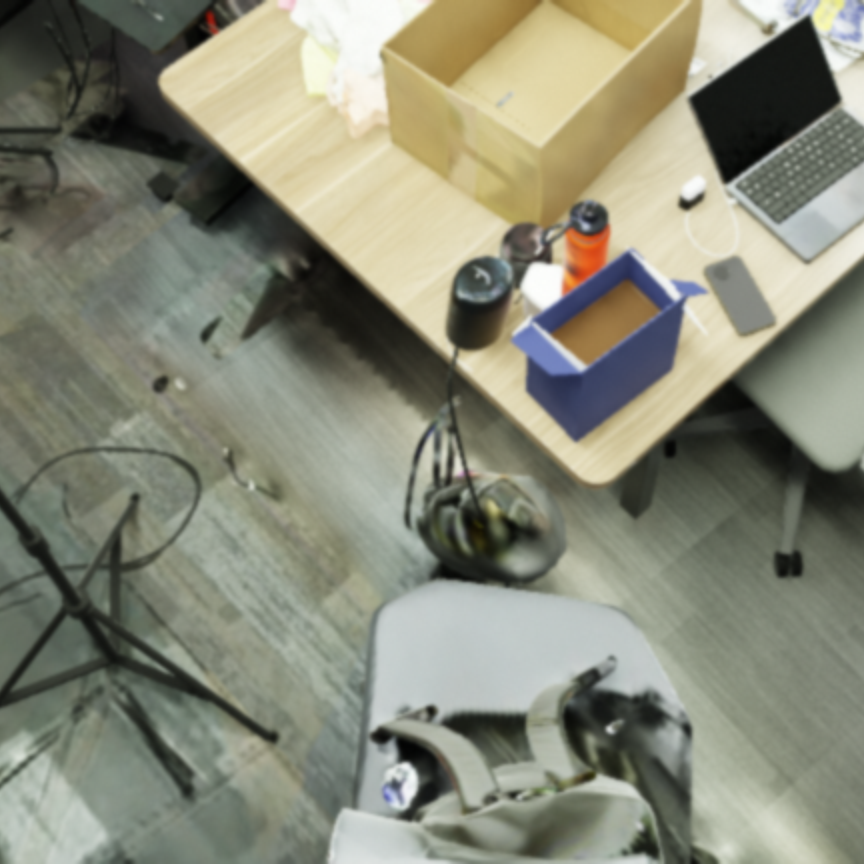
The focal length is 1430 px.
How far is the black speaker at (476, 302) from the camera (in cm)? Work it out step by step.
Actual span ≈ 10.4 cm
Edges: (448, 298), (509, 308)
Span in the image = √((509 − 448)² + (308 − 298)²) = 62 px
Depth = focal length × actual span / span in the image = 1430 × 10.4 / 62 = 239.9 cm
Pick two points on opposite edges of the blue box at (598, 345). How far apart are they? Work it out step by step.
Actual span ≈ 32.6 cm
Edges: (532, 396), (683, 281)
Span in the image = √((683 − 532)² + (396 − 281)²) = 190 px
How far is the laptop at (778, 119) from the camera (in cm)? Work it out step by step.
Actual span ≈ 36.9 cm
Edges: (736, 61), (857, 226)
Span in the image = √((857 − 736)² + (226 − 61)²) = 205 px
Depth = focal length × actual span / span in the image = 1430 × 36.9 / 205 = 257.4 cm
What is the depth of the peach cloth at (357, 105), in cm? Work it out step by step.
Actual span ≈ 12.4 cm
Edges: (353, 70), (361, 137)
Span in the image = √((361 − 353)² + (137 − 70)²) = 67 px
Depth = focal length × actual span / span in the image = 1430 × 12.4 / 67 = 264.7 cm
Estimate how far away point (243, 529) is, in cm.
308.5
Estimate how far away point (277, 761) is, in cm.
285.5
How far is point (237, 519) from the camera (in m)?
3.096
